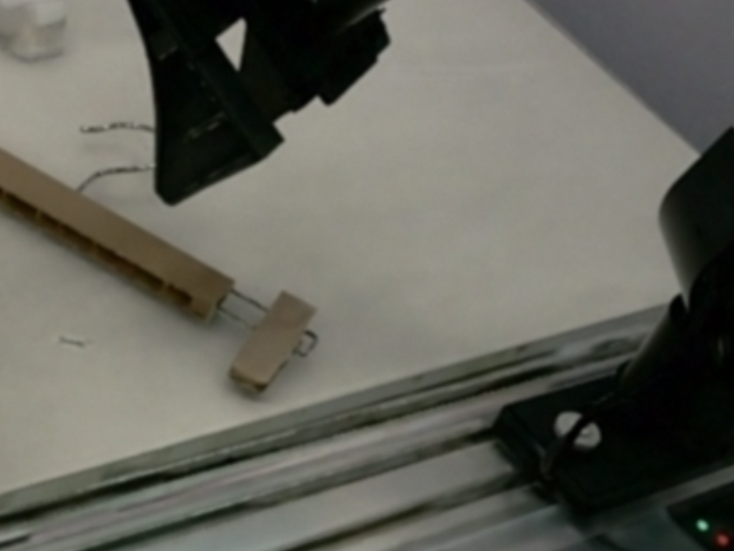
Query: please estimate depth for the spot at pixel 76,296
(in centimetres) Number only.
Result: 73.6
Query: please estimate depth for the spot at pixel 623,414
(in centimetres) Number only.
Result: 78.0
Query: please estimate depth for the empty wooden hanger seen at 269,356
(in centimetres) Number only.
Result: 72.7
